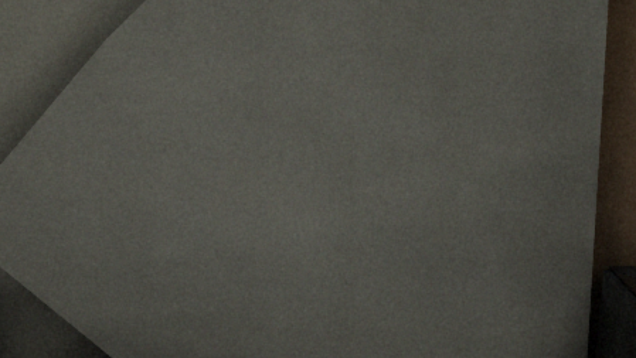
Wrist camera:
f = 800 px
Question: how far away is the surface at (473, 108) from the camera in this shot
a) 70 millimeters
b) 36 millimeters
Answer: a)

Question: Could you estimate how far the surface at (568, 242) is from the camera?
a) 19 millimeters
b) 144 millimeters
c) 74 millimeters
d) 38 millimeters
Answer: c)

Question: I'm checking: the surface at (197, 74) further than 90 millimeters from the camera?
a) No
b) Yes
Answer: a)

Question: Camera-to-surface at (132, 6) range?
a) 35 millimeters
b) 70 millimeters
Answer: b)

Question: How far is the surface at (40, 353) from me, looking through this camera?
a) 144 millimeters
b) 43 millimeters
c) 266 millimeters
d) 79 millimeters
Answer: d)

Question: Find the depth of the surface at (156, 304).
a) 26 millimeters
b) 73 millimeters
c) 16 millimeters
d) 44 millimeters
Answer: b)

